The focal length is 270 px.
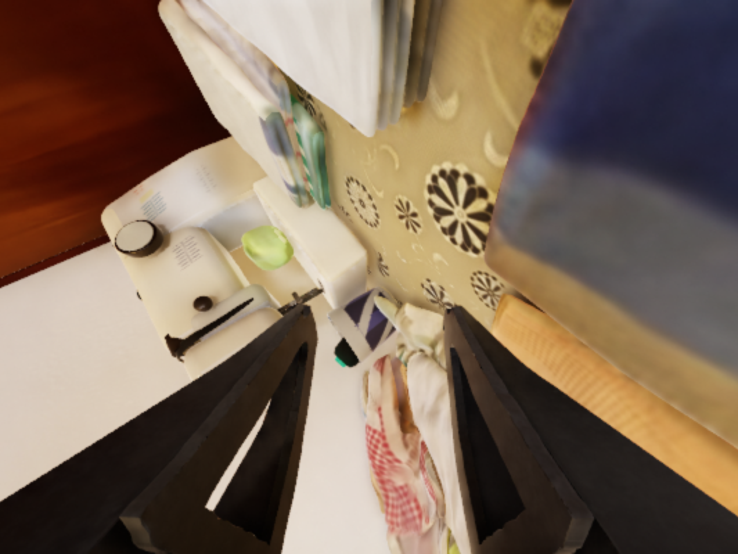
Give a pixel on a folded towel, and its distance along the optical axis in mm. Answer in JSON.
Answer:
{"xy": [220, 72], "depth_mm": 302}

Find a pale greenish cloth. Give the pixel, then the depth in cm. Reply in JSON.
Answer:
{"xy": [413, 327], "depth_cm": 33.1}

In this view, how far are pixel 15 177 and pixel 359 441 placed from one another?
648 millimetres

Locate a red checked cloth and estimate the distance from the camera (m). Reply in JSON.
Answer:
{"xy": [393, 452], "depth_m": 0.389}

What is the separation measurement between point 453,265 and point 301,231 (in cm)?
24.8

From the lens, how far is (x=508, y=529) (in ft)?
0.15

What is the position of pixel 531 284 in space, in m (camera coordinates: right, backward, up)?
(0.079, -0.123, -0.004)

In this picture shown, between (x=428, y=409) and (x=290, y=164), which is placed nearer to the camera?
(x=428, y=409)

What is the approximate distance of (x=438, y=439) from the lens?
282 millimetres

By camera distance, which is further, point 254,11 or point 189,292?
point 189,292

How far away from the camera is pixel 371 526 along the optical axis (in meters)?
0.40

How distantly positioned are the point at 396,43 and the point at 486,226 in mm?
109

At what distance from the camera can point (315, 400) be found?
1.549 feet

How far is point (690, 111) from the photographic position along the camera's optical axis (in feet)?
0.18

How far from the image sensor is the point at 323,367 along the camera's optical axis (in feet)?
1.63

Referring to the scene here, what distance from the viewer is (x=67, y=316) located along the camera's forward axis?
0.54 m

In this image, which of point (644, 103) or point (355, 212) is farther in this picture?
point (355, 212)

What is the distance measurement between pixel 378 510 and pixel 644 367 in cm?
44.7

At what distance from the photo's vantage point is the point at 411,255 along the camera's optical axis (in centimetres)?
29.4

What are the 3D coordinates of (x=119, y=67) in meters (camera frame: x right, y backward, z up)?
(-0.340, -0.416, 0.291)
